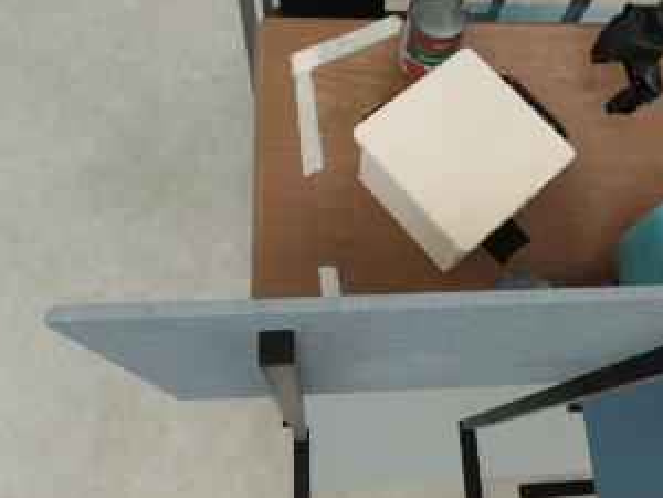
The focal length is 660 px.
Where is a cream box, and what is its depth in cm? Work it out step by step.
Location: (456, 180)
Opposite edges: (398, 223), (527, 106)
Apparent size = √((527 - 398)² + (223 - 106)²) = 174 px
Real size ≈ 16.7 cm
Distance from the camera = focal length × real size / apparent size = 660 × 16.7 / 174 = 63.3 cm
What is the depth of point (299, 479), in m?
1.157
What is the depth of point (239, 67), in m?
1.477
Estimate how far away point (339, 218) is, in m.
0.663
